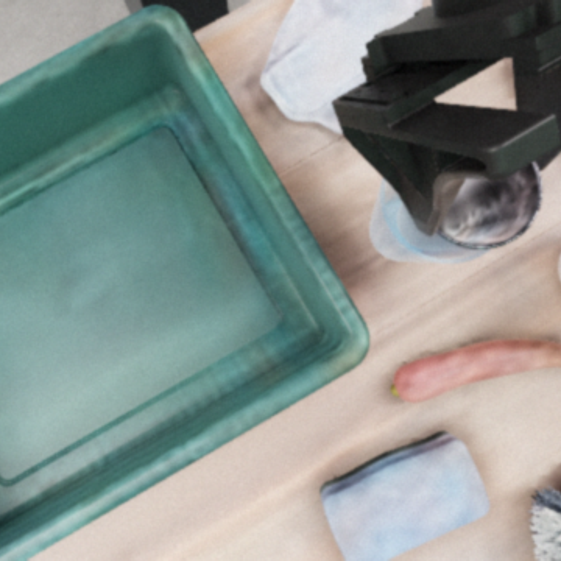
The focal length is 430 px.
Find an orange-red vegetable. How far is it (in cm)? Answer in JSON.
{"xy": [474, 366], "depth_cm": 31.6}
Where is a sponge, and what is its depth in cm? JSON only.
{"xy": [448, 496], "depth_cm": 30.8}
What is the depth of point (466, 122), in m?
0.132
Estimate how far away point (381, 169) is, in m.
0.212
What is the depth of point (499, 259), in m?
0.350
